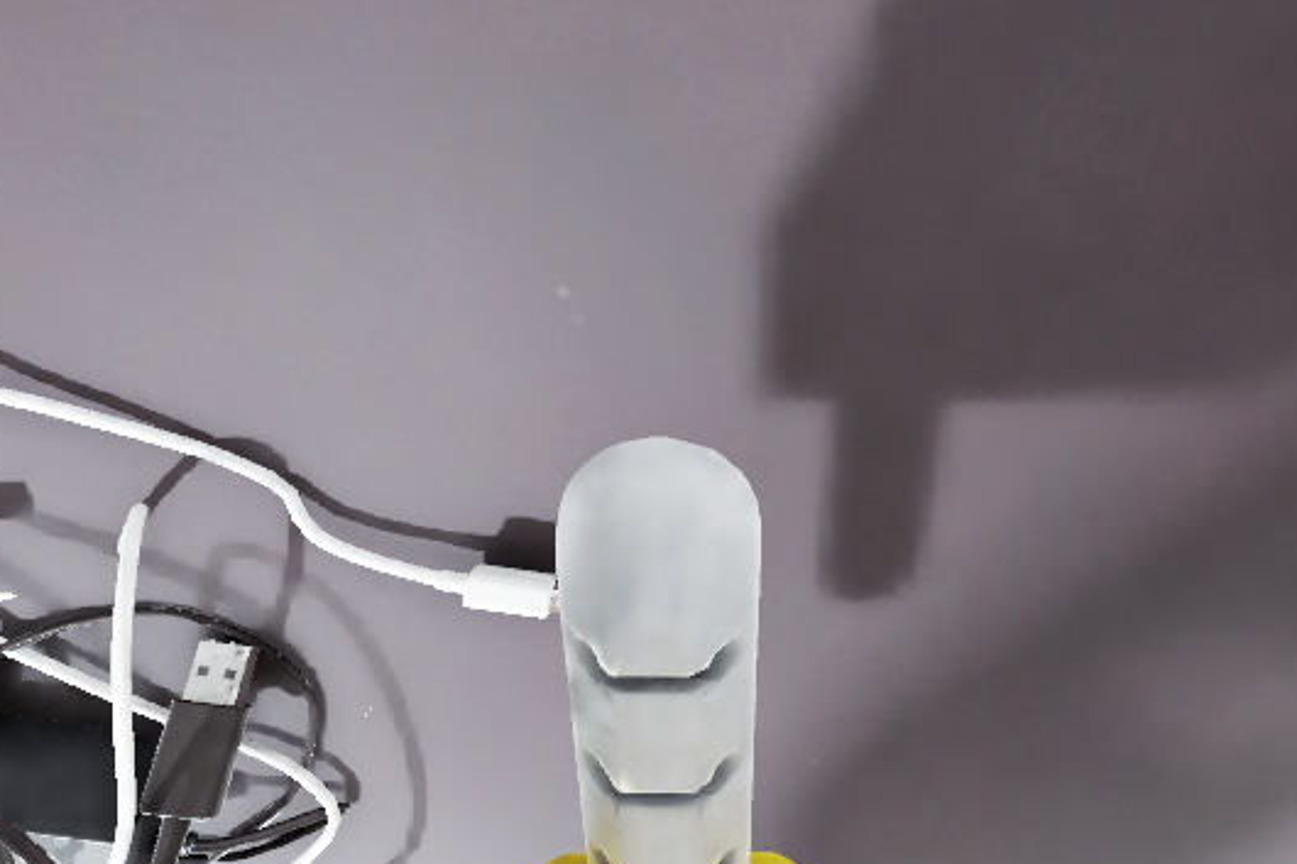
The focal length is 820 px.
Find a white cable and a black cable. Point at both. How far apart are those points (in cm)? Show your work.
White cable: pixel (534, 600), depth ≈ 16.4 cm
Black cable: pixel (172, 789), depth ≈ 17.1 cm
Offset across the image ≈ 8.8 cm
Depth offset = 17.1 − 16.4 = 0.7 cm
Total distance = √(offset across the image² + depth offset²) = √(8.8² + 0.7²) = 8.8 cm
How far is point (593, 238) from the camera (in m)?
0.147
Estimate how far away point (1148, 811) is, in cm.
21.3
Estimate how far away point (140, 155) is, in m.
0.141
